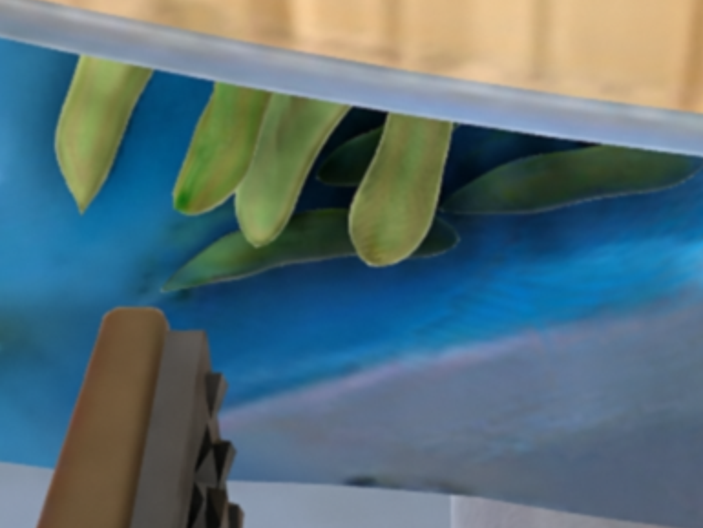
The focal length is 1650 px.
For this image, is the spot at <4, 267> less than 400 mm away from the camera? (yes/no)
Yes.
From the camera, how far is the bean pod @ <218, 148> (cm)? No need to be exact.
Depth: 26 cm.
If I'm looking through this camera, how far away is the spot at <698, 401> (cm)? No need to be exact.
Estimated at 30 cm.
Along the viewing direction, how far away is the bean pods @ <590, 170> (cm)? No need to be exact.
It's about 28 cm away.
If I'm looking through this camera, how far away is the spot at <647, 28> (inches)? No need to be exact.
The spot at <647, 28> sits about 6 in away.
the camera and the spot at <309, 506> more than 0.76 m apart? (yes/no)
Yes.
